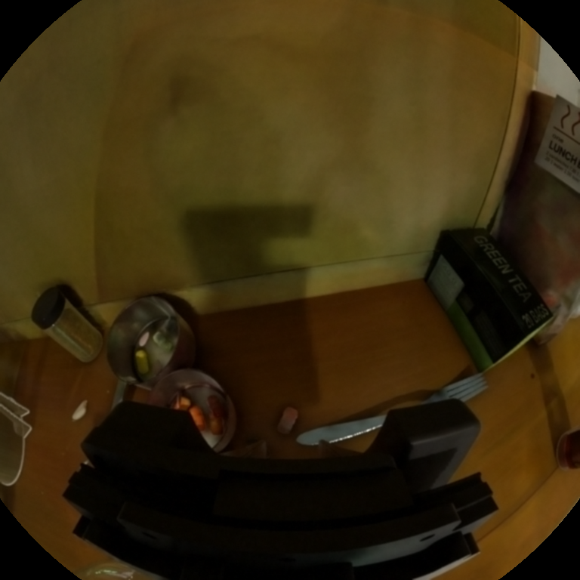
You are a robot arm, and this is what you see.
In camera coordinates, the fork at (365, 425) has a depth of 172 mm.
The estimated depth of the surface at (140, 181) from the camera is 140 mm.
The depth of the surface at (97, 395) minus the depth of the surface at (320, 103) comes out to 59 mm.
Measured from the camera, the surface at (35, 225) is 128 mm away.
From where the picture was taken, the surface at (236, 371) is about 212 mm away.
In camera coordinates, the surface at (187, 287) has a depth of 219 mm.
In camera coordinates, the surface at (328, 371) has a depth of 211 mm.
The fork at (365, 425) and the surface at (320, 103) are 238 mm apart.
